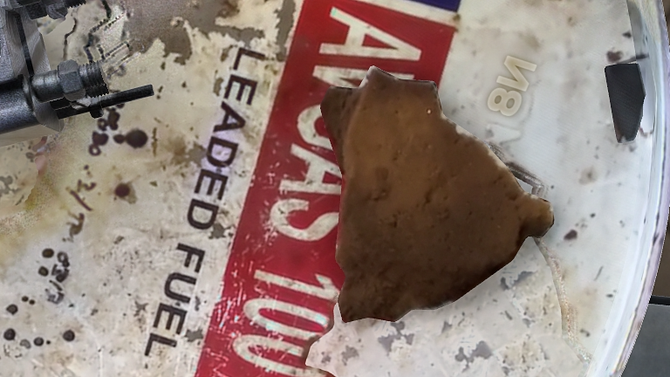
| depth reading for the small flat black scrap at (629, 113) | 75.7 centimetres |
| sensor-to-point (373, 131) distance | 74.4 centimetres |
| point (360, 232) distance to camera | 74.3 centimetres |
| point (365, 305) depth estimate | 75.1 centimetres |
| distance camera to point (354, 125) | 74.7 centimetres |
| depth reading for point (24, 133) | 70.7 centimetres |
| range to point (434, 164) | 74.2 centimetres |
